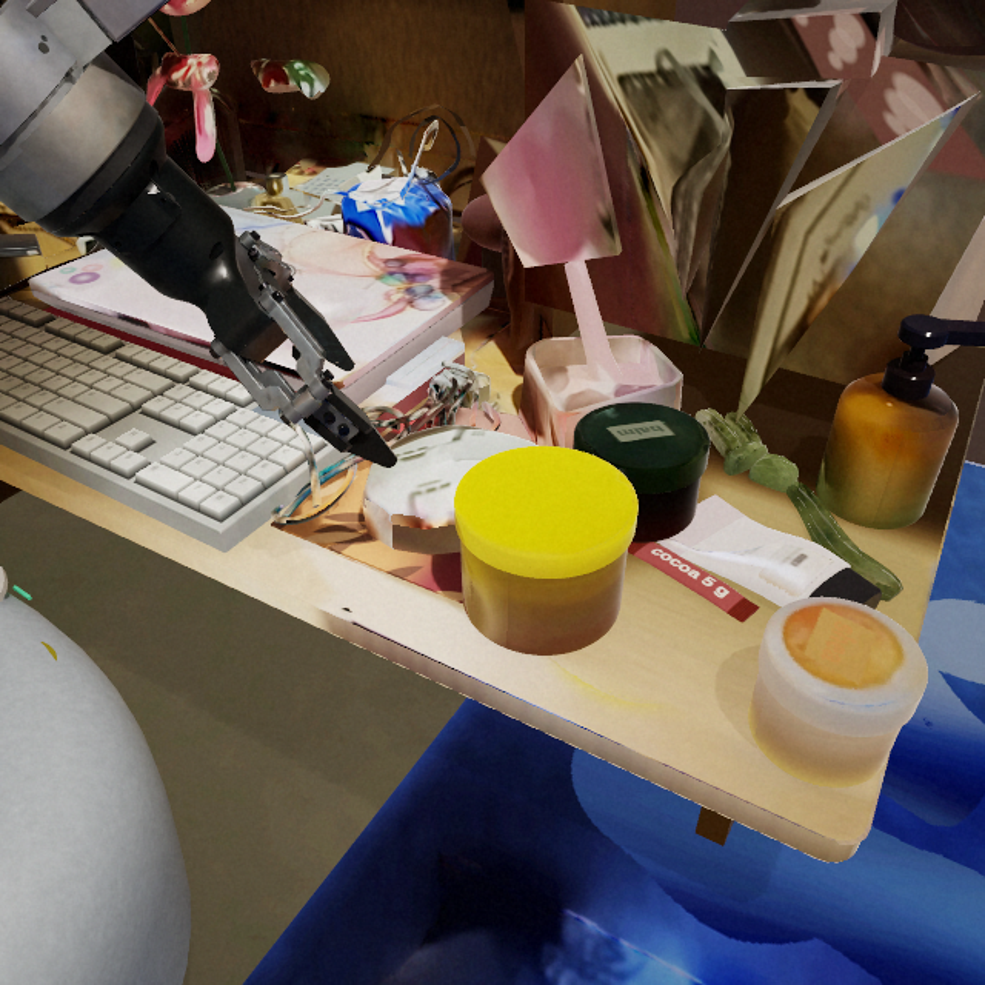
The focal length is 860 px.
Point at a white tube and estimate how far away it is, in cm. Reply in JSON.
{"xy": [771, 577], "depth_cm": 47.3}
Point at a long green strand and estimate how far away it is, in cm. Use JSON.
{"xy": [733, 440], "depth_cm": 59.4}
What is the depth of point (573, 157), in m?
0.566
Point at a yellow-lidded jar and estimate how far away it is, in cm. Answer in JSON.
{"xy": [573, 607], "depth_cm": 43.2}
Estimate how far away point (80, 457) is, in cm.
56.6
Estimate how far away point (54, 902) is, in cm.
42.1
